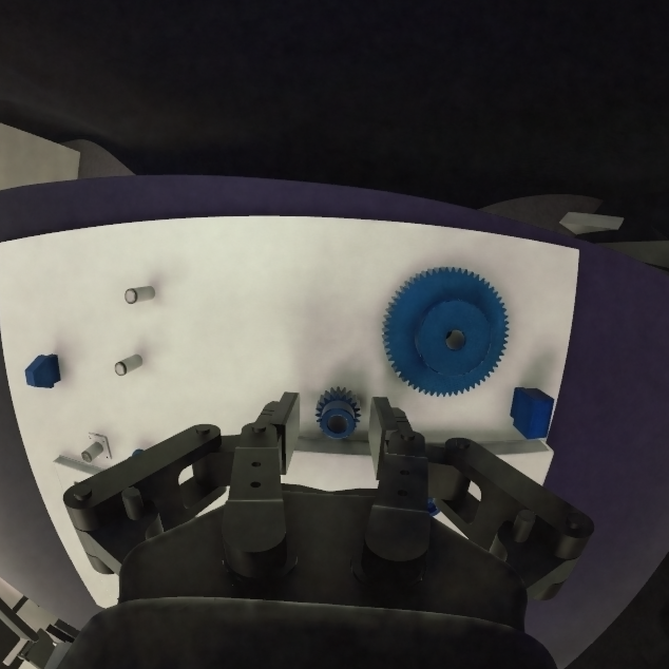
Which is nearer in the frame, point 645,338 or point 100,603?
point 645,338

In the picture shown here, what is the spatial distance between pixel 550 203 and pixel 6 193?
1.27 metres

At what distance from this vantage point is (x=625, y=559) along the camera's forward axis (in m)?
0.21

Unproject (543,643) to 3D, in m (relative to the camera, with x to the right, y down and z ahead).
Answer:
(0.255, 0.375, 0.235)

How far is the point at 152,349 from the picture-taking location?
0.17m

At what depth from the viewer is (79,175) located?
0.94m

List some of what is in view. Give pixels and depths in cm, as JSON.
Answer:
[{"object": "blue rectangular block", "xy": [531, 417], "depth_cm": 14.2}, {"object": "small blue block", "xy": [45, 378], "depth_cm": 15.9}]

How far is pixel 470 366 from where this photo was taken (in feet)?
0.47

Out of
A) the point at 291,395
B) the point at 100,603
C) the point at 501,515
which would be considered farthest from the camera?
the point at 100,603

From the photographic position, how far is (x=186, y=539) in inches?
2.28

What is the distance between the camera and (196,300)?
162 mm

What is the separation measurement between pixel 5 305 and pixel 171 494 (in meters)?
0.22

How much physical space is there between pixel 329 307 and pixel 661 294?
22.7cm

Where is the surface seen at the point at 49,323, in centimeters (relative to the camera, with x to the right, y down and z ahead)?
(-18.6, -0.7, 16.8)

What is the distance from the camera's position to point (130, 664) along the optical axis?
15mm

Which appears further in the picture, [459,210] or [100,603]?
[100,603]

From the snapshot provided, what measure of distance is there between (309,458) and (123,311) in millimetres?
128

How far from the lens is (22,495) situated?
21.2 cm
